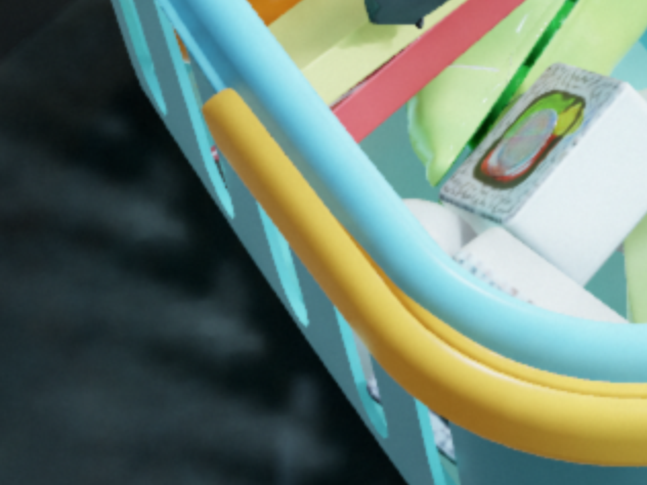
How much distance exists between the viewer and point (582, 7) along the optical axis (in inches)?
31.48

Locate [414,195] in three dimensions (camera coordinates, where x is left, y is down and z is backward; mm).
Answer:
(-19, -10, -797)

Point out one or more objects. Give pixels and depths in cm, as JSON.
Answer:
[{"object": "white small block", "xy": [570, 156], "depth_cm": 74.0}]

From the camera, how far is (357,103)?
0.774 m

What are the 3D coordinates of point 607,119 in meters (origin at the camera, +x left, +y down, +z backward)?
(-0.055, -0.024, -0.741)

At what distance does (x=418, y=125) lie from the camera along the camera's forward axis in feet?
2.566

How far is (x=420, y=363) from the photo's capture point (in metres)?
0.611

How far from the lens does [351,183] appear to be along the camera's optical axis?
24.69 inches

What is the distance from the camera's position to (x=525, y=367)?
608 mm

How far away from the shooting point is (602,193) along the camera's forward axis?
74.3 cm

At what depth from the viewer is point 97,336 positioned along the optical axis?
30.40 inches

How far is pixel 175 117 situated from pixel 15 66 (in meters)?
0.054

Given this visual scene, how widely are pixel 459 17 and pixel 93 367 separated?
10.3cm

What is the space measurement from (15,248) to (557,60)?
0.119 metres
